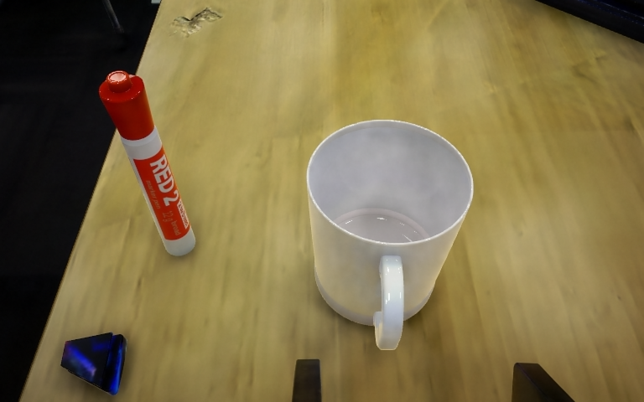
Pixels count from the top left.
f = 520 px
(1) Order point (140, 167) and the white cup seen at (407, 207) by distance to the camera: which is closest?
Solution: point (140, 167)
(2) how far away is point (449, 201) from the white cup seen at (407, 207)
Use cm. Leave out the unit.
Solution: 3.7
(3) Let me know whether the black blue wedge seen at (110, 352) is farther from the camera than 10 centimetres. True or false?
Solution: true
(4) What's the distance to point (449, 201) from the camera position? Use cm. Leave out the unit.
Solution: 25.3
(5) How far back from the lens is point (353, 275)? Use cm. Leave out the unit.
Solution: 22.9
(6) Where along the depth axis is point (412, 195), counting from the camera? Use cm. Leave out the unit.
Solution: 27.8
